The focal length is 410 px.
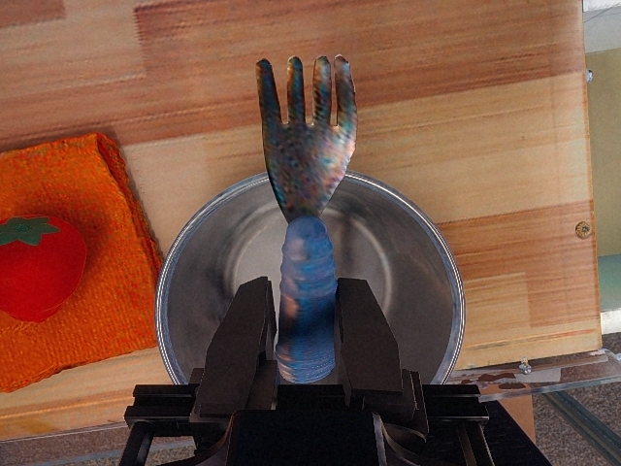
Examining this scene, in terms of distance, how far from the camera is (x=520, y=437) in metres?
0.501

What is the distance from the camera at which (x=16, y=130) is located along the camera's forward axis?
0.190 meters

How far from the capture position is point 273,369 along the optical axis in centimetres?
11.5

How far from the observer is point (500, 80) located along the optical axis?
0.616ft

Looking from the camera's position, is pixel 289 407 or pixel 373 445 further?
pixel 289 407

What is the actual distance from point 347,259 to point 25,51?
0.175m

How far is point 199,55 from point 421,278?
141 mm

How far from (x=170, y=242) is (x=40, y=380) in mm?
96

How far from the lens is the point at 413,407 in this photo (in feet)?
0.339

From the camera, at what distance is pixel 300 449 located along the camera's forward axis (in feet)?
0.236

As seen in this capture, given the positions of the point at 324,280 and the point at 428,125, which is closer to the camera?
the point at 324,280

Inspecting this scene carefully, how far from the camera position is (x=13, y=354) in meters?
0.195

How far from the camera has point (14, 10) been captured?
182 mm

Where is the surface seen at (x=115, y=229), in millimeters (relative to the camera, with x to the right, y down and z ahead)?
(-89, -2, 188)

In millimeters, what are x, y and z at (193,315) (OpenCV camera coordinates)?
(-51, 36, 180)

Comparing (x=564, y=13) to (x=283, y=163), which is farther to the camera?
(x=564, y=13)

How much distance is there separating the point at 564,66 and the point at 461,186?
70 mm
